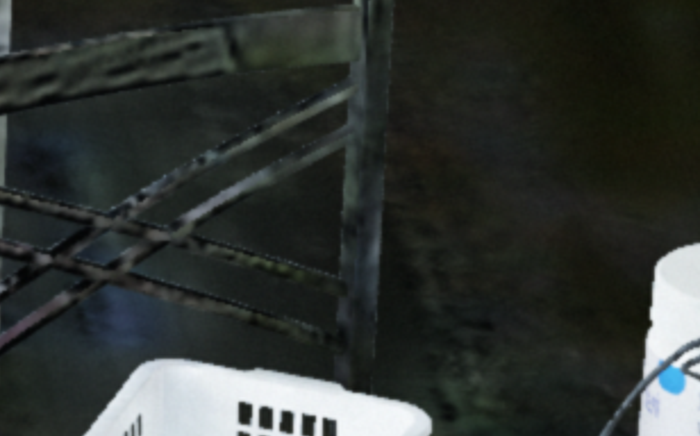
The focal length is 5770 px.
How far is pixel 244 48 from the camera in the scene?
166.09 inches

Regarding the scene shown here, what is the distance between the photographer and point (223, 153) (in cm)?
424.6

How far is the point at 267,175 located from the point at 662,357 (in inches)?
29.38

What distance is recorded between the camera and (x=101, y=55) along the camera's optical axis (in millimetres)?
4160

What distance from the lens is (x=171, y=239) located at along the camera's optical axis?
4252 millimetres

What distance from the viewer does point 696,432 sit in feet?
11.731

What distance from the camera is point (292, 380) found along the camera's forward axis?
143.31 inches

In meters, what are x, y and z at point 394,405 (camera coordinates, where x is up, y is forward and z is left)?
(-0.117, 3.610, -0.028)

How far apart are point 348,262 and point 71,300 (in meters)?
0.228

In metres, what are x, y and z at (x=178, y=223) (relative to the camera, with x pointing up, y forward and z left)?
(-0.004, 4.254, 0.126)

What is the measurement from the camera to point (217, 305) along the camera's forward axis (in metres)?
4.294

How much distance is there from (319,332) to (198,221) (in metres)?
0.148

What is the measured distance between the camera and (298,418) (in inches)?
142.99

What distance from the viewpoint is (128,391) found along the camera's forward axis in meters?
3.605

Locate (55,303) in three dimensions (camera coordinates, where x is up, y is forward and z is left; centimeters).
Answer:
(-6.2, 422.3, 21.5)
